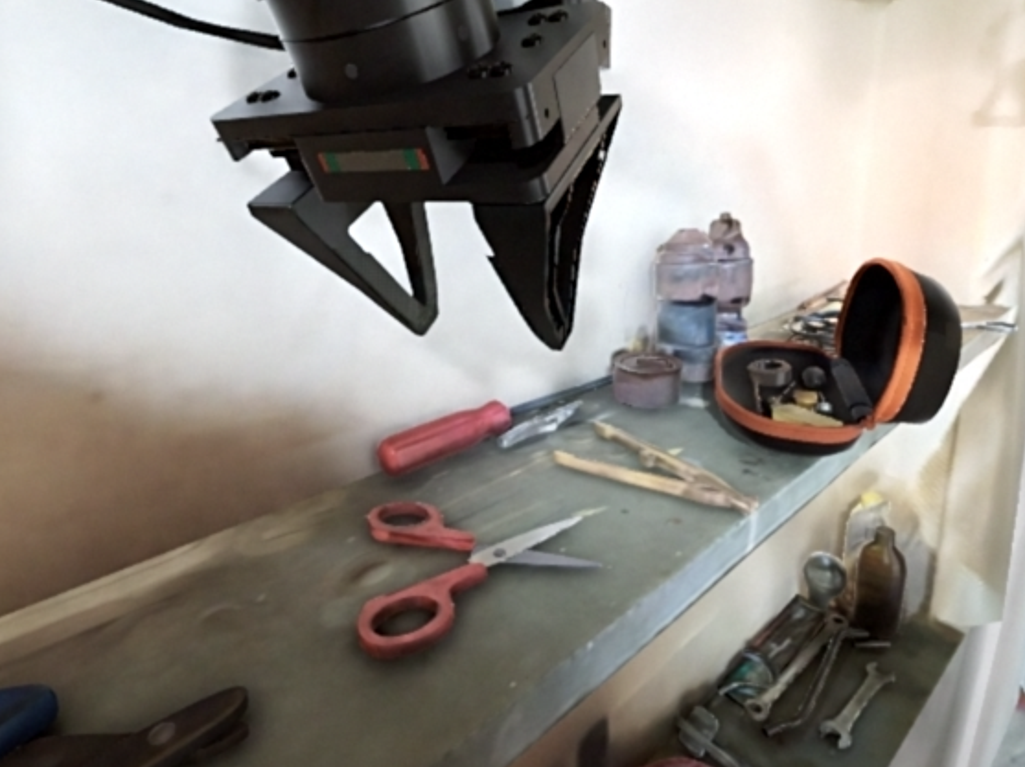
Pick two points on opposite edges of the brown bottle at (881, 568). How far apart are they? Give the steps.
Physical span ≈ 15.3 cm
Opposite edges: (875, 636), (885, 526)
Span in the image = √((885 − 875)² + (636 − 526)²) = 110 px
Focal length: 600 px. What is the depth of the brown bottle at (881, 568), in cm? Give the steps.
Distance from the camera = focal length × physical span ÷ span in the image = 600 × 15.3 ÷ 110 = 83.5 cm
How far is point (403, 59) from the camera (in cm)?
14.2
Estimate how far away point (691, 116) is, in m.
0.534
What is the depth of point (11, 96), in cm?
23.9
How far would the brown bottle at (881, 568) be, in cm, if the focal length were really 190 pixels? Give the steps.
Distance from the camera = focal length × physical span ÷ span in the image = 190 × 15.3 ÷ 110 = 26.4 cm
